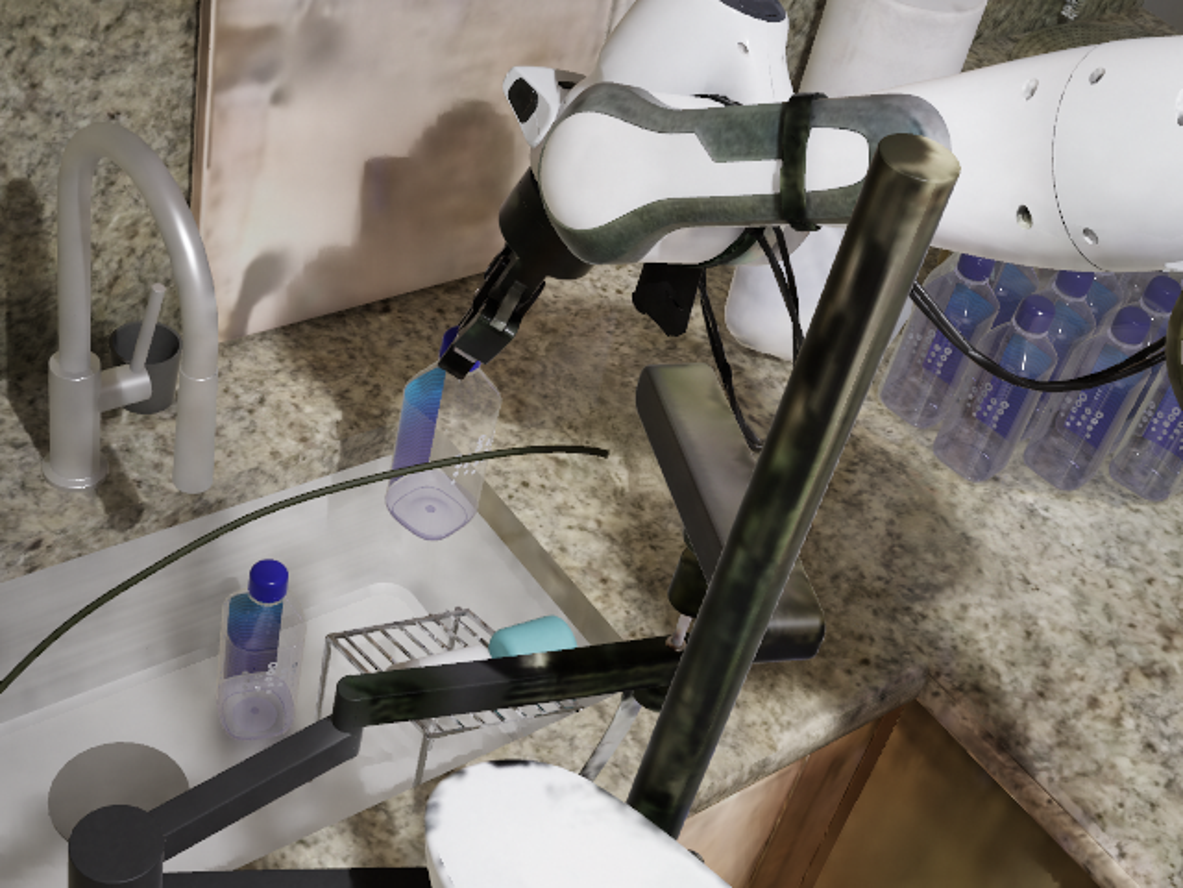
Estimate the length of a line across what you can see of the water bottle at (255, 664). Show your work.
True span ≈ 6.8 cm
Opposite edges: (218, 661), (300, 668)
Apparent span = √((300 − 218)² + (668 − 661)²) = 82 px
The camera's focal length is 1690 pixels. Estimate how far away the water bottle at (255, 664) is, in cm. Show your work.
Depth = focal length × true span / apparent span = 1690 × 6.8 / 82 = 140.1 cm
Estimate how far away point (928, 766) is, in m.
1.397
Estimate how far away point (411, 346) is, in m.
1.508
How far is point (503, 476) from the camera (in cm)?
140.7
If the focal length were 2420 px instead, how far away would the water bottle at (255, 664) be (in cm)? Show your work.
Depth = focal length × true span / apparent span = 2420 × 6.8 / 82 = 200.7 cm
